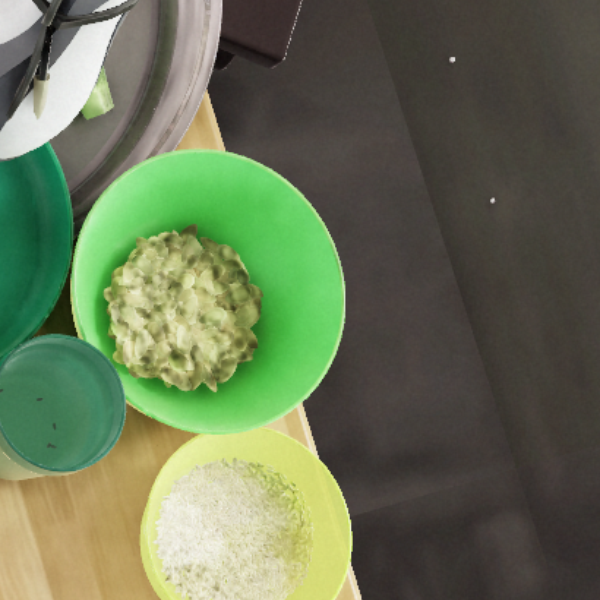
The camera is separated from the spot at pixel (x=502, y=248) by 4.27 meters.
The Euclidean distance from the green bowl at (x=136, y=204) to the dark green cup at (x=60, y=429) measures 0.13 meters.
Seen from the camera, of the spot at pixel (x=384, y=220) and the yellow bowl at (x=180, y=463) the further one is the spot at pixel (x=384, y=220).
The depth at the green bowl at (x=136, y=204) is 3.33 meters.
The range from the camera to the dark green cup at (x=60, y=429) is 3.31 meters.
In the comparison between the spot at pixel (x=44, y=529) and the spot at pixel (x=353, y=0), the closer to the camera is the spot at pixel (x=44, y=529).
Of the spot at pixel (x=129, y=208) and the spot at pixel (x=379, y=470), the more remote from the camera is the spot at pixel (x=379, y=470).
